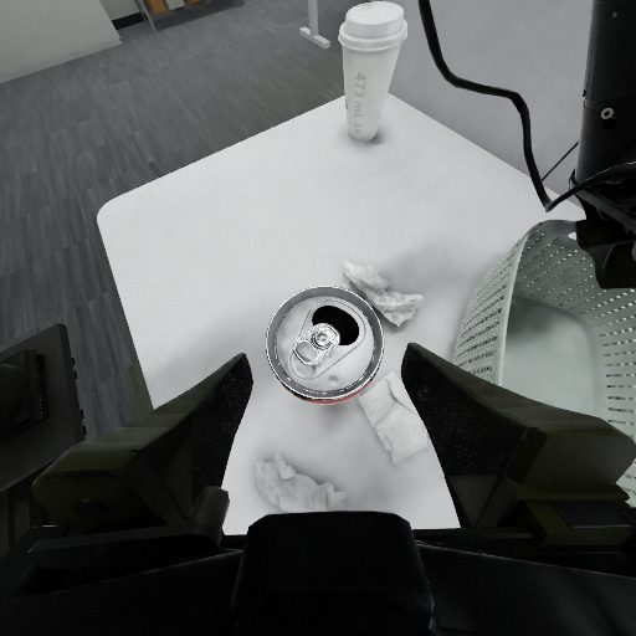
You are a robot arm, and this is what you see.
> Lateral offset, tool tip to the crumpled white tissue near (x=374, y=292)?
Maybe 62 mm to the right.
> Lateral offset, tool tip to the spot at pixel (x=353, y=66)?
Maybe 43 mm to the right.
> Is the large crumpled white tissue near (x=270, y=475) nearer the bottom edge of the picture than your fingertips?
Yes.
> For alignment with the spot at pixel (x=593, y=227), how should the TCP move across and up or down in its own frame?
It's 182 mm to the right and 68 mm up in the gripper's frame.
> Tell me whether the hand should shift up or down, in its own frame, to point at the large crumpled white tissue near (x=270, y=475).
Move the gripper down.
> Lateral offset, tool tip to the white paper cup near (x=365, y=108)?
Maybe 69 mm to the right.
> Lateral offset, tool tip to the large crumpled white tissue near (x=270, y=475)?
Maybe 46 mm to the left.
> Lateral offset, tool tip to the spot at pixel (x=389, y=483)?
Maybe 61 mm to the right.
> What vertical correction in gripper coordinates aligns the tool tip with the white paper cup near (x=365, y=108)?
Shift 238 mm up.
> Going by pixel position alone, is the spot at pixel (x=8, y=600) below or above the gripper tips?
In the photo, the spot at pixel (x=8, y=600) is below the gripper tips.
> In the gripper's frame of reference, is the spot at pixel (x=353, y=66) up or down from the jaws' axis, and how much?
The up/down offset of the spot at pixel (x=353, y=66) from the tool axis, in the gripper's own frame, is 272 mm up.
